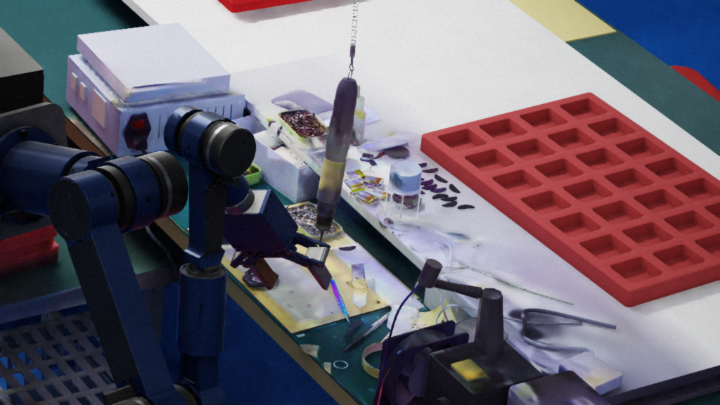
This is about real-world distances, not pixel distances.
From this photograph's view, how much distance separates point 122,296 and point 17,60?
44.7 cm

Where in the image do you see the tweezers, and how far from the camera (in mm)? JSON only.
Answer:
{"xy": [359, 338], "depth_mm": 4163}

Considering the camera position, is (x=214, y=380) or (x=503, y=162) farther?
(x=503, y=162)

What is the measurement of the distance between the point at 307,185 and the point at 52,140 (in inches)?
33.70

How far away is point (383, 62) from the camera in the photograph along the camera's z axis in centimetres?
479.0

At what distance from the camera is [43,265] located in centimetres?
453.8

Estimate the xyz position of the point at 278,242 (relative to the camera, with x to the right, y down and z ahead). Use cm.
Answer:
(-10.4, 5.0, 356.2)

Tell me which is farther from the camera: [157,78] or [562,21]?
[562,21]

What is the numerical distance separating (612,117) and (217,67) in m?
0.655

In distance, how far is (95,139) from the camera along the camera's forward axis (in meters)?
4.626

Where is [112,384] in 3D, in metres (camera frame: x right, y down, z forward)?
(-0.425, 0.313, 4.826)

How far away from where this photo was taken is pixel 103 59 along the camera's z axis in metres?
4.584

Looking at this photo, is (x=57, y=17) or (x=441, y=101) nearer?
(x=441, y=101)

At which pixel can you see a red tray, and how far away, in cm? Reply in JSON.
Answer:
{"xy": [661, 248], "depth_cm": 426.9}

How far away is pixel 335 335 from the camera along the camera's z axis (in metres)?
4.175

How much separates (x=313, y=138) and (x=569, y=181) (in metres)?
0.416

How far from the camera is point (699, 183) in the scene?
447.9 centimetres

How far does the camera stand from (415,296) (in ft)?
14.056

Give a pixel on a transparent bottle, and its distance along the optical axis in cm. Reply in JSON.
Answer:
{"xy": [400, 211], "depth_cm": 429.4}

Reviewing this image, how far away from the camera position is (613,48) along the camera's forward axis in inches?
200.89
